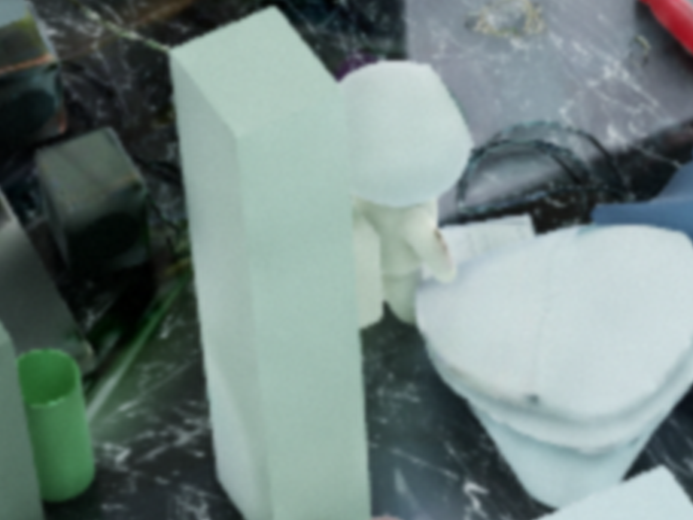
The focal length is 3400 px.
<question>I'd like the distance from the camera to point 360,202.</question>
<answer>From the lens, point 360,202 is about 2.2 m away.</answer>
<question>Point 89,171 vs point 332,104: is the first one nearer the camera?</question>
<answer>No</answer>
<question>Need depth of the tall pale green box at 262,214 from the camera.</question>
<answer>The distance between the camera and the tall pale green box at 262,214 comes out to 1.9 m.</answer>
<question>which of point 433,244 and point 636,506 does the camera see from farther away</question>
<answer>Of point 433,244 and point 636,506, the more distant from the viewpoint is point 433,244.</answer>
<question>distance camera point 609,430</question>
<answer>In this image, the depth of point 609,430 is roughly 2.1 m.</answer>
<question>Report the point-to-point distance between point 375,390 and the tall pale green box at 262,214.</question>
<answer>From point 375,390 to the tall pale green box at 262,214 it is 0.3 m.</answer>
